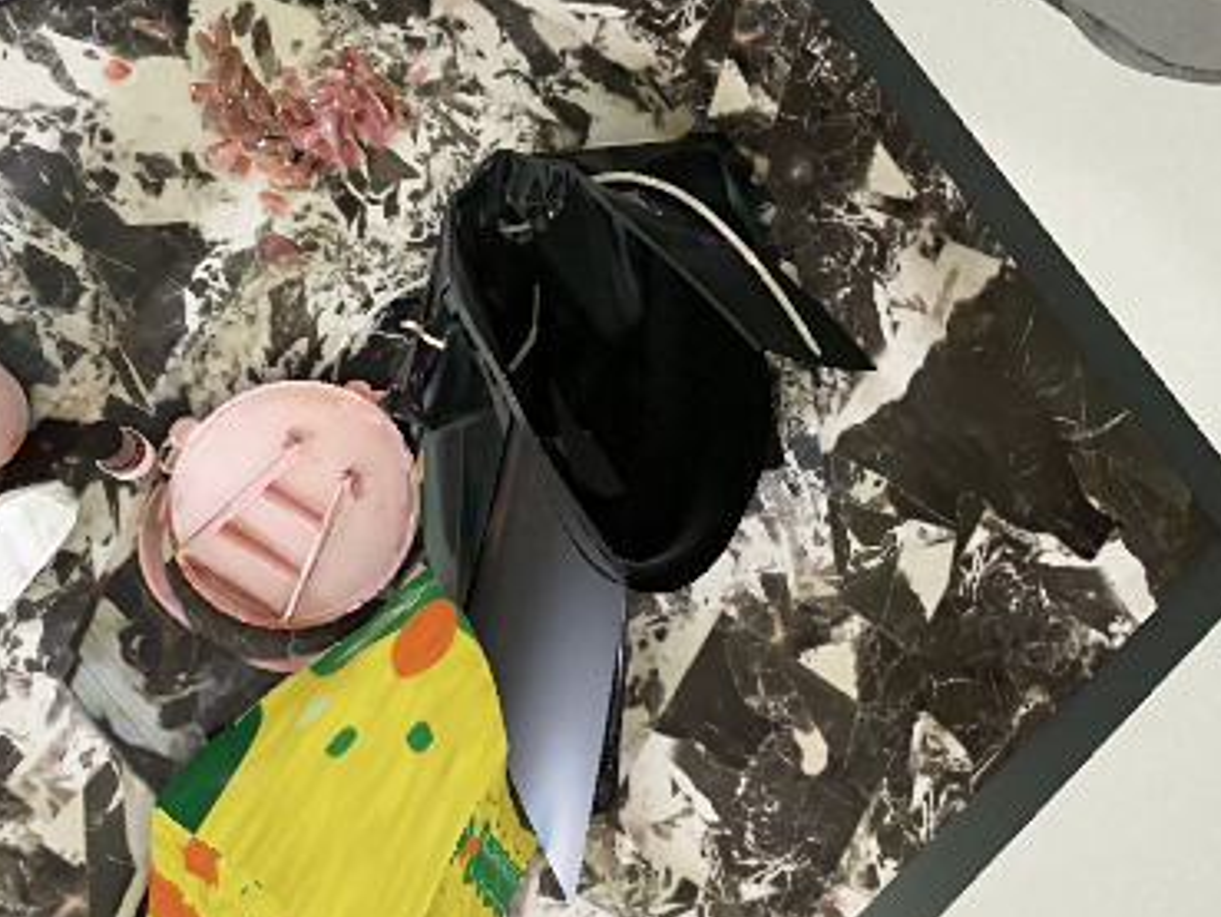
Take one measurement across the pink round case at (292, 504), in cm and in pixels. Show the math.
Physical size ≈ 13.8 cm
Edge pixels: (273, 384), (313, 625)
Size in the image = √((313 - 273)² + (625 - 384)²) = 244 px
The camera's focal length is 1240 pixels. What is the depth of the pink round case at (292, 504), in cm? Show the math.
Distance from the camera = focal length × physical size / size in the image = 1240 × 13.8 / 244 = 70.1 cm
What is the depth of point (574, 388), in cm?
75.0
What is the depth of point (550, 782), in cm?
65.9
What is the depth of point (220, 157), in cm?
73.8
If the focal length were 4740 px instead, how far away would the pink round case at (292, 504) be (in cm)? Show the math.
Distance from the camera = focal length × physical size / size in the image = 4740 × 13.8 / 244 = 268.1 cm
